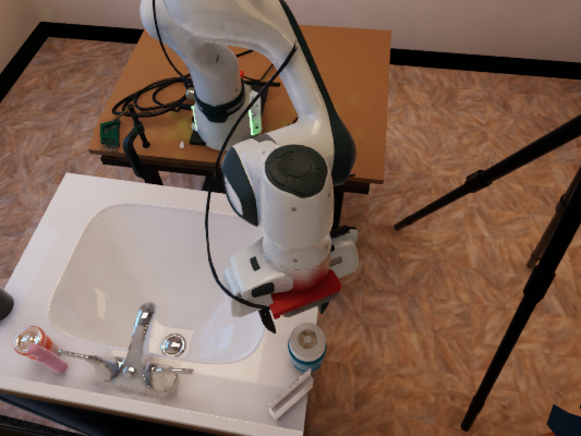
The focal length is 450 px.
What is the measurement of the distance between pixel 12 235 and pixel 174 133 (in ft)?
3.931

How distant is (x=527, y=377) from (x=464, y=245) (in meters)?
0.534

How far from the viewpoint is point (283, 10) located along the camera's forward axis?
55.2 cm

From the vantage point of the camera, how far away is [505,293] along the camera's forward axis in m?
1.769

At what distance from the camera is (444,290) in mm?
1777

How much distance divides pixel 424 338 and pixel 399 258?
0.331m

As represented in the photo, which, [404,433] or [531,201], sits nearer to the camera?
[404,433]

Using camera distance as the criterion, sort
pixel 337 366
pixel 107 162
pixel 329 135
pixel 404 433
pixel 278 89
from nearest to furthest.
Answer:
pixel 329 135 → pixel 107 162 → pixel 278 89 → pixel 404 433 → pixel 337 366

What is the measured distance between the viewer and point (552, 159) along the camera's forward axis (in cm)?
213.7

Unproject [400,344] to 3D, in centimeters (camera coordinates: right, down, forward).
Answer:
(39.7, 45.9, 166.0)

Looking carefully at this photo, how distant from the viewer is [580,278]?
180.4cm

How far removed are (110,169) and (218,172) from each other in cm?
119.2

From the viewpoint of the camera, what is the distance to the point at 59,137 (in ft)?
7.361

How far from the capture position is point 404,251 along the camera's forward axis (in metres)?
1.874

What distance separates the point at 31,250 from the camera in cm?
91.9

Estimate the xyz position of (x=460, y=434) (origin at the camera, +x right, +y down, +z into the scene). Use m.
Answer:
(0.551, 0.702, 1.497)

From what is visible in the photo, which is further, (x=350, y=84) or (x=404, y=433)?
(x=404, y=433)
